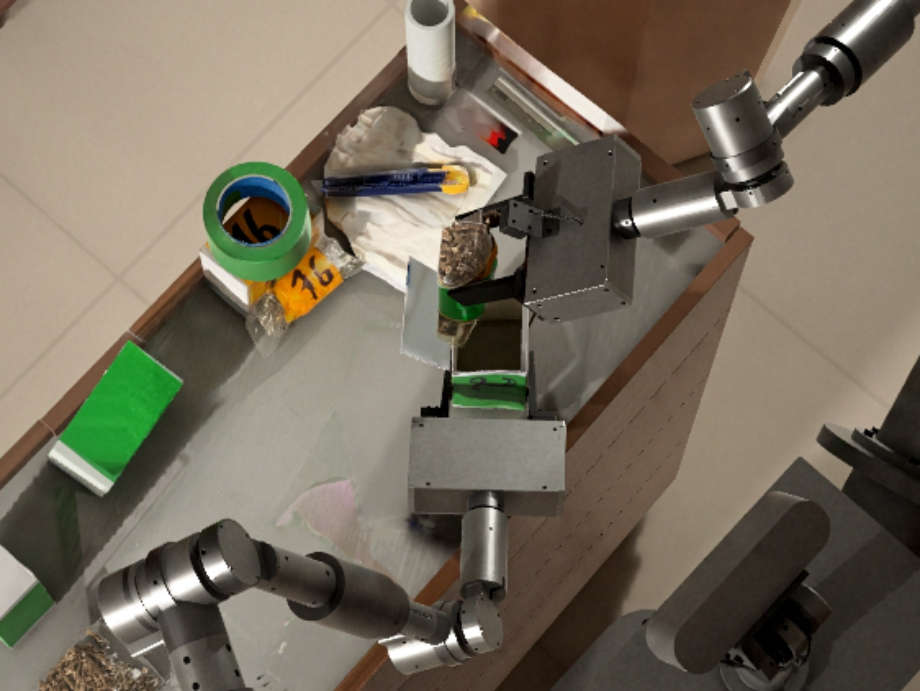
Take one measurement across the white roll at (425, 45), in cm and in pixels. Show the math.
Physical size ≈ 4.9 cm
Edges: (405, 45), (454, 45)
Size in the image = 454 − 405 = 49 px
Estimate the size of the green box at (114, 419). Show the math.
Physical size ≈ 14.2 cm
Edges: (74, 477), (156, 360)
Size in the image = √((156 − 74)² + (477 − 360)²) = 143 px
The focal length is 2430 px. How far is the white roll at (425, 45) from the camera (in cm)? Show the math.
Distance = focal length × physical size ÷ size in the image = 2430 × 4.9 ÷ 49 = 243.0 cm
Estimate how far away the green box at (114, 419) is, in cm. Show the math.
Distance = focal length × physical size ÷ size in the image = 2430 × 14.2 ÷ 143 = 241.3 cm
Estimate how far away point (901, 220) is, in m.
3.590
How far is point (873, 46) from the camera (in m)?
2.079
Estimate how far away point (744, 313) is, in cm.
354.6
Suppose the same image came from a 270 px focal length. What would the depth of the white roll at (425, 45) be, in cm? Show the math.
Distance = focal length × physical size ÷ size in the image = 270 × 4.9 ÷ 49 = 27.0 cm
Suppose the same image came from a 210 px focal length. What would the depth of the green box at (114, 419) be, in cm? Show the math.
Distance = focal length × physical size ÷ size in the image = 210 × 14.2 ÷ 143 = 20.9 cm
